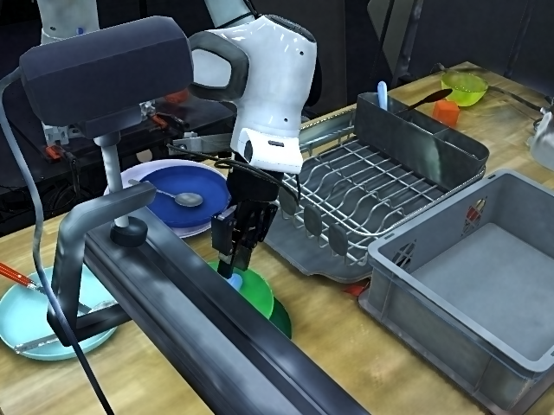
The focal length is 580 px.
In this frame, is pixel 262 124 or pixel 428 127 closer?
pixel 262 124

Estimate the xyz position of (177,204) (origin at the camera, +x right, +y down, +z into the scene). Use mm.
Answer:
(-191, -6, 1106)

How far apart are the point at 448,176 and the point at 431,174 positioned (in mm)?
40

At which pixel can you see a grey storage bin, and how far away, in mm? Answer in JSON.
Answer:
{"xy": [470, 321], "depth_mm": 765}

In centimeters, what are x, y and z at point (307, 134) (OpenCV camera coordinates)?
(6.2, -14.8, 117.2)

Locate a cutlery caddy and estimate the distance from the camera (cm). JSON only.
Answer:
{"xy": [378, 130], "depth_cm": 119.3}

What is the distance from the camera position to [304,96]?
74.0cm

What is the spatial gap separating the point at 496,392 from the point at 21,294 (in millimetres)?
713

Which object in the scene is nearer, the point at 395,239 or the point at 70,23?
the point at 395,239

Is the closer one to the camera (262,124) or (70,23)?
(262,124)

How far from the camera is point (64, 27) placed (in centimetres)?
116.3

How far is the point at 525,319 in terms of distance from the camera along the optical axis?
93.4cm

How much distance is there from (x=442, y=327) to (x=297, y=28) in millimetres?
453

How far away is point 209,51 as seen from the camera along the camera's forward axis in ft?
2.387

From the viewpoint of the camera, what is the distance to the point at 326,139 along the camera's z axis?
1.224 meters

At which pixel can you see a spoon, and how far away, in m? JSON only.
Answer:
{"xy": [187, 199], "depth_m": 1.116}

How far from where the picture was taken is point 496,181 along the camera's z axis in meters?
1.055

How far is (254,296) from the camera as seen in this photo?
0.879 metres

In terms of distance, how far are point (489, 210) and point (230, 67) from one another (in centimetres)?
62.3

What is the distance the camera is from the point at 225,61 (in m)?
0.722
